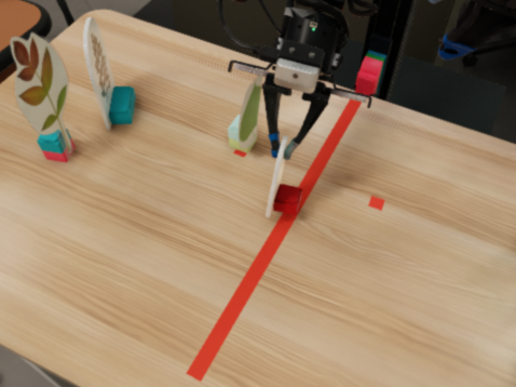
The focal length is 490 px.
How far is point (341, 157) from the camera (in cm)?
74.8
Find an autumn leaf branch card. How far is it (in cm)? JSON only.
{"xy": [40, 65], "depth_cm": 61.8}
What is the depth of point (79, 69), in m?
0.84
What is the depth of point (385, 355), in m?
0.58
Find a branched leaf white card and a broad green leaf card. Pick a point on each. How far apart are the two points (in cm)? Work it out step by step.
Branched leaf white card: pixel (98, 65), depth ≈ 70.7 cm
Broad green leaf card: pixel (246, 125), depth ≈ 68.8 cm
Offset across the image ≈ 23.2 cm
Depth offset = 70.7 − 68.8 = 1.9 cm
Straight-line distance = √(offset across the image² + depth offset²) = √(23.2² + 1.9²) = 23.3 cm
